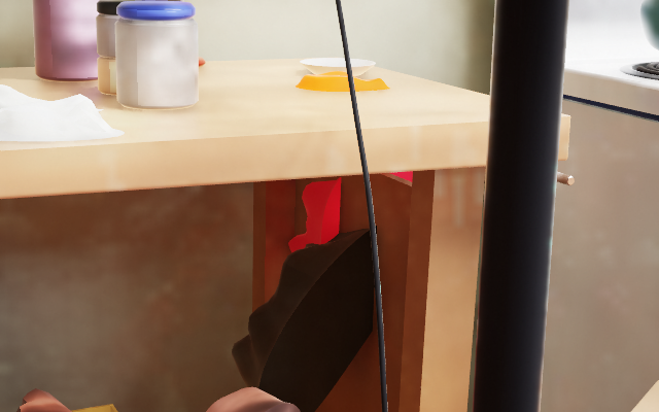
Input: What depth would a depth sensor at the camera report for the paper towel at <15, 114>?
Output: 0.89 m
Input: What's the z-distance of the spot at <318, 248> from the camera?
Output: 1.34 m
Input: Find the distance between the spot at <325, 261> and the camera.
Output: 1.29 m
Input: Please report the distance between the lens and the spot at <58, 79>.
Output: 1.22 m
